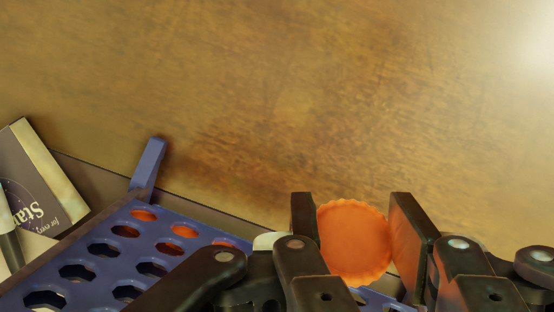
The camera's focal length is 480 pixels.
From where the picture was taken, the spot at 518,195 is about 39.8 centimeters away.
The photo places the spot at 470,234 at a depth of 41.3 centimeters.
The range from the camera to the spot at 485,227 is 40.9 centimeters.
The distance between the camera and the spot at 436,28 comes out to 37.6 centimeters.
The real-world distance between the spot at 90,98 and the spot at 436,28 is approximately 30.3 centimeters.
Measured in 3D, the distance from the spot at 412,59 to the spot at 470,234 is 15.7 centimeters.
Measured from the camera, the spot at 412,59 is 38.5 centimeters away.
